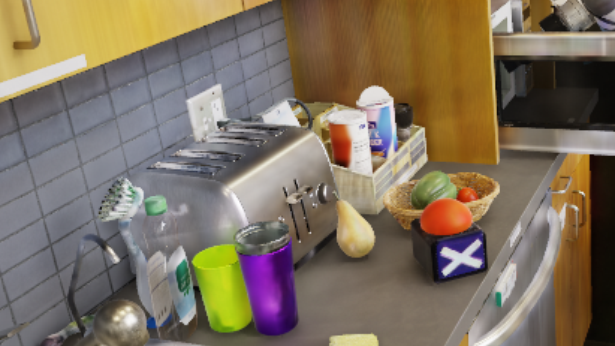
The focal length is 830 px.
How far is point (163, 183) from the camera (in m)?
1.333
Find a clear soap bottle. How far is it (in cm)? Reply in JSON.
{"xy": [178, 321], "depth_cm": 122.9}
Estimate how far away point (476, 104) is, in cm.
178.9
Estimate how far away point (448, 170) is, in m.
1.822
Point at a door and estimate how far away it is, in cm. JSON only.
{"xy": [579, 180], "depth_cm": 225.3}
